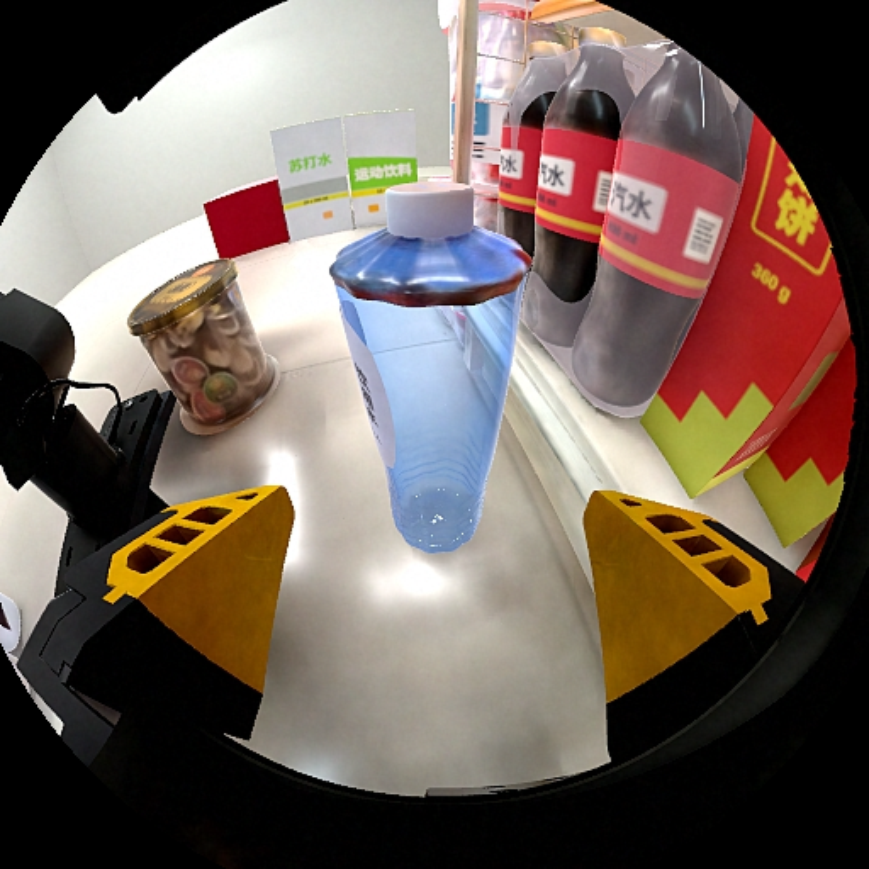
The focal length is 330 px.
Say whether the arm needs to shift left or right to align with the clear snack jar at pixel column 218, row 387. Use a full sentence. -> The lateral correction needed for the clear snack jar at pixel column 218, row 387 is to the left.
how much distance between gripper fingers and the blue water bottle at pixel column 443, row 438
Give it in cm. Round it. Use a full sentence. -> The blue water bottle at pixel column 443, row 438 lies roughly 6 centimetres from the fingertips.
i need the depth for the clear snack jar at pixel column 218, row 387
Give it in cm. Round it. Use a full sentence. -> From where the picture was taken, the clear snack jar at pixel column 218, row 387 is about 34 centimetres away.
